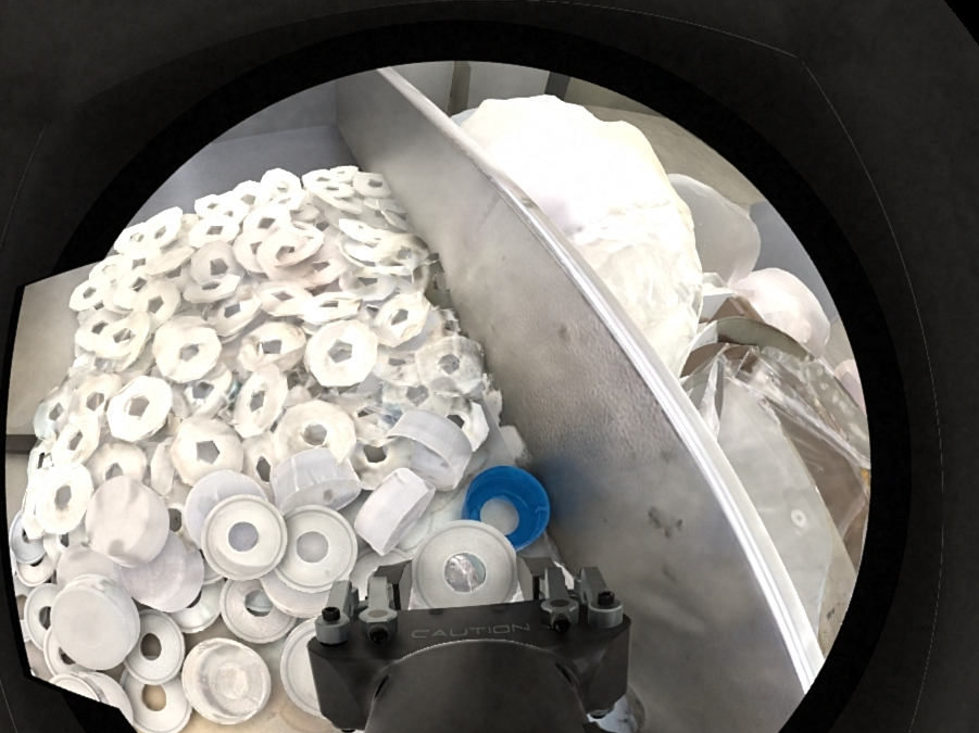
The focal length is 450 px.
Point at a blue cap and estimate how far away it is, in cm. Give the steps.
Location: (528, 488)
Endpoints: (471, 482), (546, 526)
Apparent size = sqrt((546 - 471)^2 + (526 - 482)^2) = 87 px
True size ≈ 6.0 cm
Depth = focal length * true size / apparent size = 450 * 6.0 / 87 = 31.0 cm
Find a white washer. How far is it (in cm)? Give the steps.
Location: (450, 541)
Endpoints: (411, 566), (515, 559)
Apparent size = sqrt((515 - 411)^2 + (566 - 559)^2) = 104 px
True size ≈ 5.3 cm
Depth = focal length * true size / apparent size = 450 * 5.3 / 104 = 22.9 cm
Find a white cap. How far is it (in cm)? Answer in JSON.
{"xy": [122, 525], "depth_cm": 21.7}
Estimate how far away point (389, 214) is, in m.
0.415
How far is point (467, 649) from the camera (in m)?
0.083
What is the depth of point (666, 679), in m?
0.208
